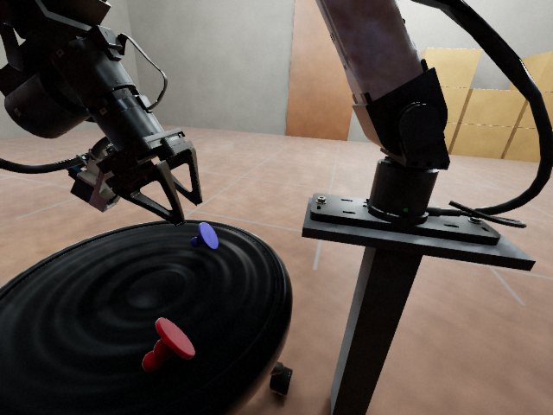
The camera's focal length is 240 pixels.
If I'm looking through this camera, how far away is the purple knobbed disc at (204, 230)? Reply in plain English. In this image, the depth of the purple knobbed disc at (204, 230) is roughly 33.4 cm.
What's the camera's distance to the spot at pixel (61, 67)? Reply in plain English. The depth of the spot at pixel (61, 67) is 23.8 cm.
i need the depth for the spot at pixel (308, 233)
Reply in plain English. The depth of the spot at pixel (308, 233) is 26.9 cm.
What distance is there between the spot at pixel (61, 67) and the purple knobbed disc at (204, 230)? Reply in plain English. The Euclidean distance from the spot at pixel (61, 67) to the purple knobbed disc at (204, 230) measures 22.3 cm.
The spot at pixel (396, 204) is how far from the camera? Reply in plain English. The spot at pixel (396, 204) lies at roughly 26.2 cm from the camera.
